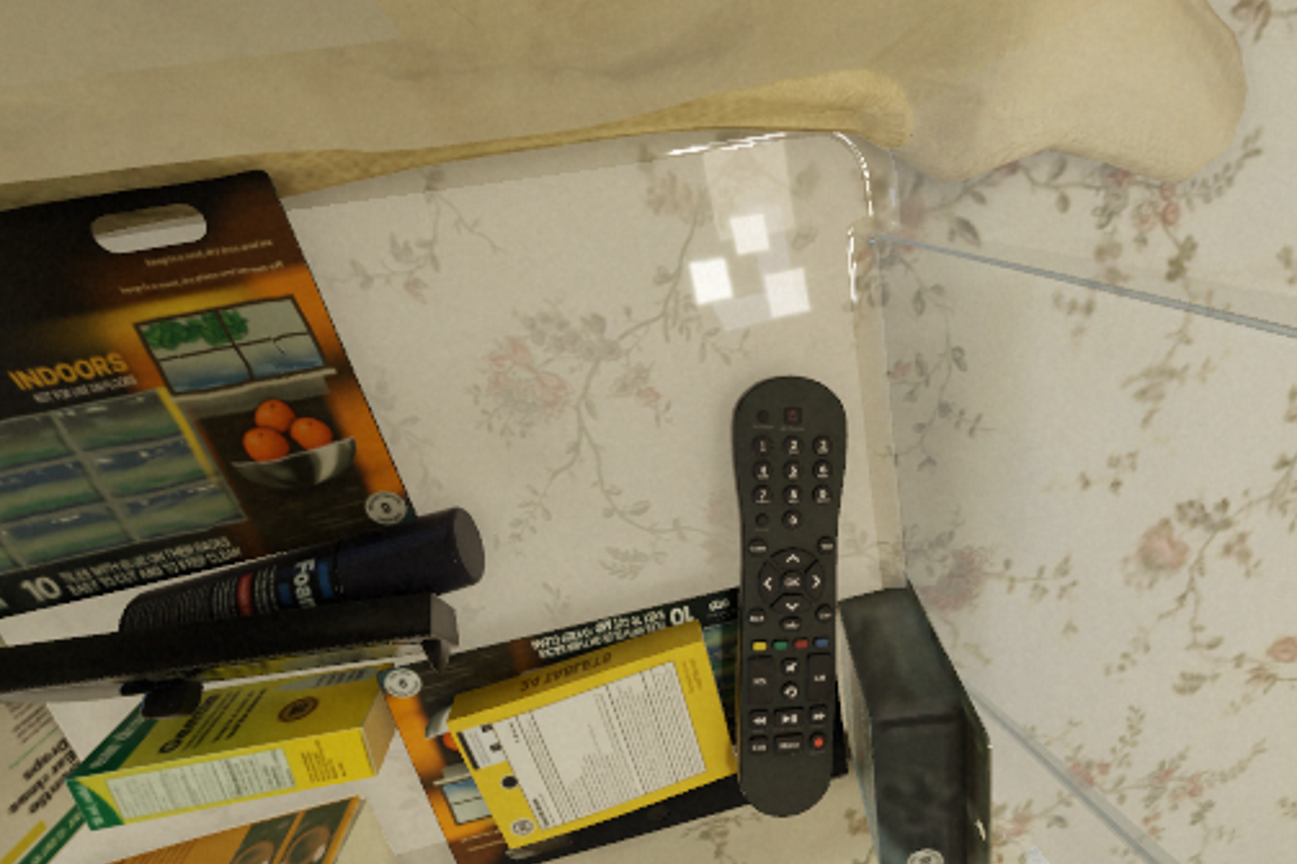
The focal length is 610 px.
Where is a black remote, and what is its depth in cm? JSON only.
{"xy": [780, 674], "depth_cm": 26.5}
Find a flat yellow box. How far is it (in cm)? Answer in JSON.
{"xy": [555, 764], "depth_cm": 26.9}
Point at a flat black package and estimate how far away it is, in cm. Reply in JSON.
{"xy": [253, 437], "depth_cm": 22.1}
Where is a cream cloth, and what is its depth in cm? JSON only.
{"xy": [854, 96], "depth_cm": 21.3}
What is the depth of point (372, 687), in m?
0.26
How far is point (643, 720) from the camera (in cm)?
27.1
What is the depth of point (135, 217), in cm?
20.3
